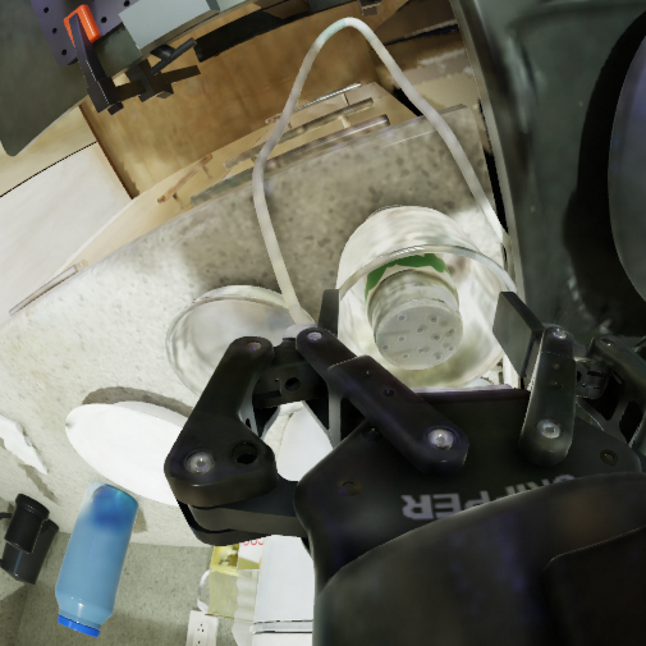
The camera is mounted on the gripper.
Are the camera and the blue water bottle at (104, 525) separated by more than 26cm? Answer yes or no.
Yes.

depth check: the paper towel at (14, 430) vs the surface at (26, 252), which is farther
surface at (26, 252)

From the camera's point of view, which is nearer: the surface at (282, 97) or the surface at (535, 23)?
surface at (535, 23)

Note to self: check how much farther the surface at (152, 166) is from the camera than the surface at (594, 330). In cm, please.
85.2

I want to know how far the surface at (246, 339) is from the camera. In cm, please.
11.9

Compute the depth of the surface at (192, 401) in camera coordinates. In cm, please.
37.0

